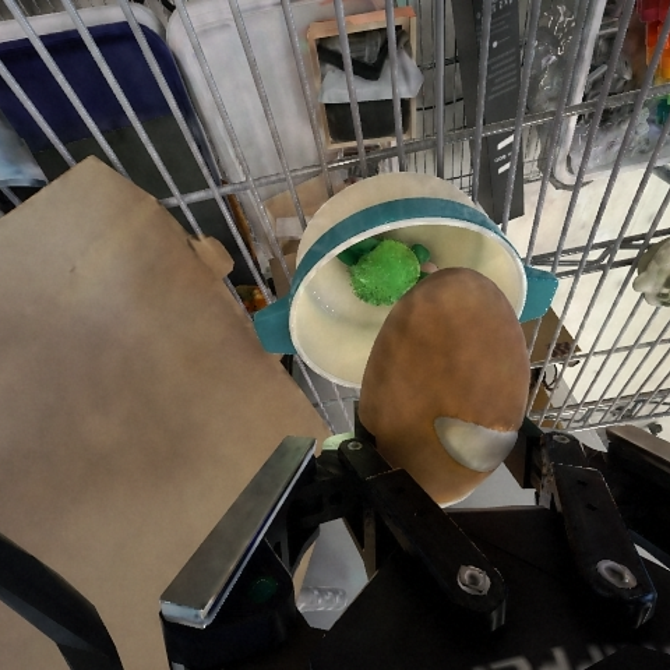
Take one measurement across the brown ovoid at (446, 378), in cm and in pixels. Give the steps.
Physical size: about 6.4 cm
Opposite edges: (386, 318), (513, 445)
Size in the image = sqrt((513 - 386)^2 + (445 - 318)^2) = 180 px
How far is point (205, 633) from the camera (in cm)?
6.2
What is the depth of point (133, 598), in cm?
19.6
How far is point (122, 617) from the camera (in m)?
0.19
